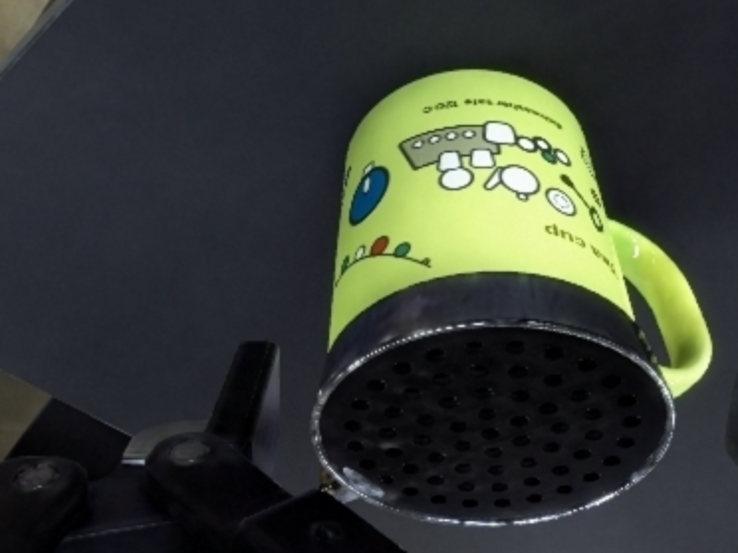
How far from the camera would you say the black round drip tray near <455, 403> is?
0.202 metres
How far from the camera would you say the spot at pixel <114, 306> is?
0.350 metres
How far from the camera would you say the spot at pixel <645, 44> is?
0.252 metres
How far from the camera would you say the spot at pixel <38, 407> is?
1.741 metres
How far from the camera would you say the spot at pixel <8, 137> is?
0.285 metres
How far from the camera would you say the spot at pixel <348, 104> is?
0.271 metres
